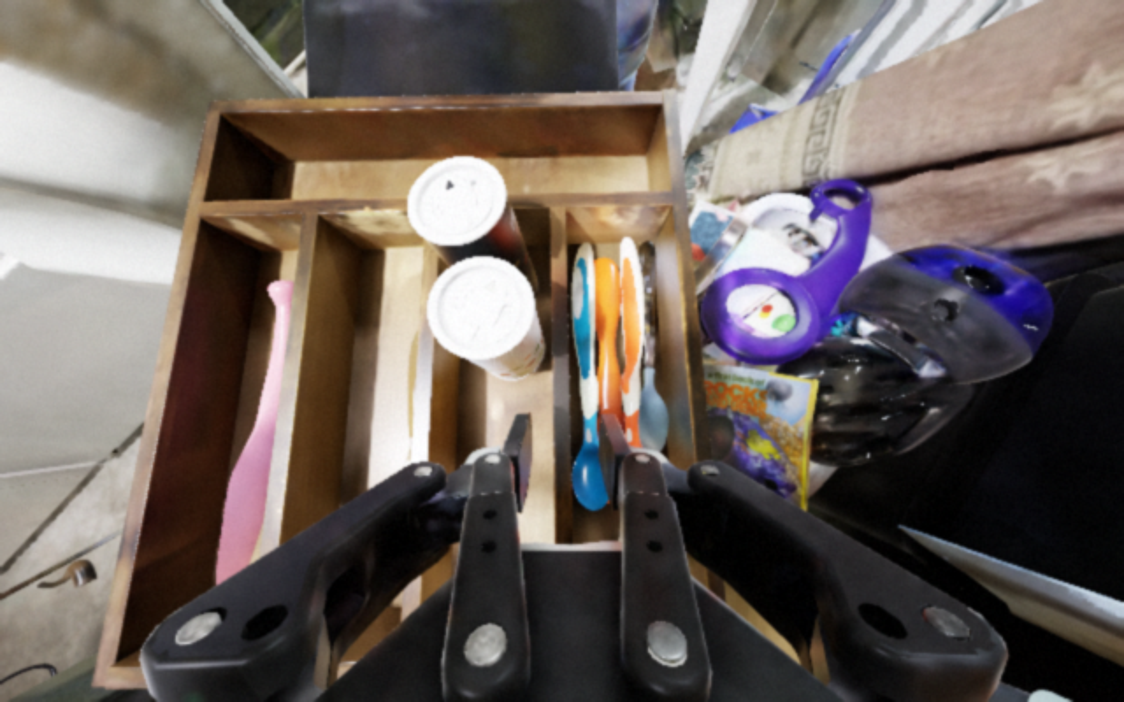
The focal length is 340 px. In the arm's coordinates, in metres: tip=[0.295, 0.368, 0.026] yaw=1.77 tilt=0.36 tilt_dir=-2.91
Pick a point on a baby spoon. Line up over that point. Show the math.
Baby spoon: pixel (587, 495)
Where the gripper would land: (565, 430)
Offset right in the image: about 0.013 m
Offset up in the image: about -0.038 m
Image right, in the arm's axes = (cos(yaw), sin(yaw)) = (cos(1.77), sin(1.77)) = (-0.198, 0.980)
Image up, in the arm's axes = (-sin(yaw), cos(yaw)) = (-0.980, -0.198)
Move = offset right * image right + offset up * image up = 0.013 * (-0.198, 0.980) + (-0.038) * (-0.980, -0.198) = (0.035, 0.020) m
Target = tip + move = (0.295, 0.368) + (0.035, 0.020) = (0.330, 0.388) m
Length of the move = sqrt(0.035^2 + 0.020^2) = 0.040 m
Lined up before moving (within 0.02 m)? 0.040 >= 0.02, so no
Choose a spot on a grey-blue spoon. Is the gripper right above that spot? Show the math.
Grey-blue spoon: pixel (647, 427)
Where the gripper would land: (565, 430)
Offset right in the image: about 0.049 m
Offset up in the image: about -0.001 m
Image right, in the arm's axes = (cos(yaw), sin(yaw)) = (cos(1.77), sin(1.77)) = (-0.198, 0.980)
Image up, in the arm's axes = (-sin(yaw), cos(yaw)) = (-0.980, -0.198)
Move = offset right * image right + offset up * image up = 0.049 * (-0.198, 0.980) + (-0.001) * (-0.980, -0.198) = (-0.009, 0.048) m
Target = tip + move = (0.295, 0.368) + (-0.009, 0.048) = (0.286, 0.416) m
Length of the move = sqrt((-0.009)^2 + 0.048^2) = 0.049 m
Lined up (within 0.02 m)? 0.049 >= 0.02, so no
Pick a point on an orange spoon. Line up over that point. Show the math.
Orange spoon: pixel (631, 299)
Where the gripper would land: (565, 430)
Offset right in the image: about 0.042 m
Offset up in the image: about 0.078 m
Image right, in the arm's axes = (cos(yaw), sin(yaw)) = (cos(1.77), sin(1.77)) = (-0.198, 0.980)
Image up, in the arm's axes = (-sin(yaw), cos(yaw)) = (-0.980, -0.198)
Move = offset right * image right + offset up * image up = 0.042 * (-0.198, 0.980) + 0.078 * (-0.980, -0.198) = (-0.085, 0.026) m
Target = tip + move = (0.295, 0.368) + (-0.085, 0.026) = (0.210, 0.394) m
Length of the move = sqrt((-0.085)^2 + 0.026^2) = 0.089 m
Lined up before moving (within 0.02 m)? 0.089 >= 0.02, so no
